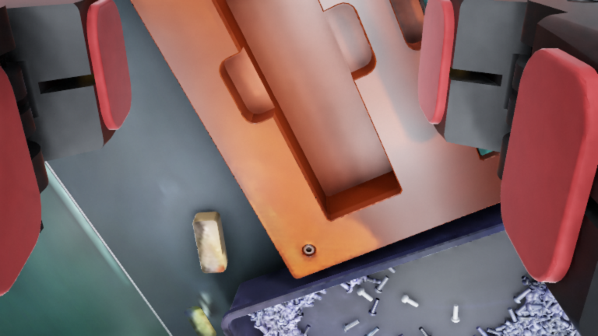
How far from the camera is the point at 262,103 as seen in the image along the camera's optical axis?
25.4cm

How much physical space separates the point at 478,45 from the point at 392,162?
13.0 centimetres

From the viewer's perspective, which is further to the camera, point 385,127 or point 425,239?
point 425,239

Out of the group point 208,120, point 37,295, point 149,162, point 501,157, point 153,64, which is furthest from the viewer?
point 37,295

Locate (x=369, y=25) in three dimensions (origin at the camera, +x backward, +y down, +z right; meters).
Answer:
(-0.223, -0.064, 0.031)

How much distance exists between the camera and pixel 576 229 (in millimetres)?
70

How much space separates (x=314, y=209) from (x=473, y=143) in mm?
138

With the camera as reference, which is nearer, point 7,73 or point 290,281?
point 7,73

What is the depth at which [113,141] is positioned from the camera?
0.936 ft

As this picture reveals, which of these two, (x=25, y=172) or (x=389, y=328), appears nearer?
(x=25, y=172)

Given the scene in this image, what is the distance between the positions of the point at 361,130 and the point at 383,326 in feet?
0.468

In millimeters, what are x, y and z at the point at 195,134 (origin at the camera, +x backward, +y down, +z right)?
(-283, -19, -59)

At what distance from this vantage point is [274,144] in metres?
0.248

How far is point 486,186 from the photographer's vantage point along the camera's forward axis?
0.256 metres

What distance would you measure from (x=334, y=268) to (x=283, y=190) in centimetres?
6.5

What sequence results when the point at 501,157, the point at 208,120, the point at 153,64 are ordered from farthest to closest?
the point at 153,64 > the point at 208,120 > the point at 501,157

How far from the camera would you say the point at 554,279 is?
7.5 cm

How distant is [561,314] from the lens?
322 millimetres

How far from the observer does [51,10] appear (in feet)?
0.385

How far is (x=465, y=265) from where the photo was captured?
313 mm

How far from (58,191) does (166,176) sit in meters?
0.068

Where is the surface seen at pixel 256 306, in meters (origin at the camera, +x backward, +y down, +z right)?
(-0.287, 0.080, -0.024)

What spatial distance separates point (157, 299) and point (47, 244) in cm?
7.8
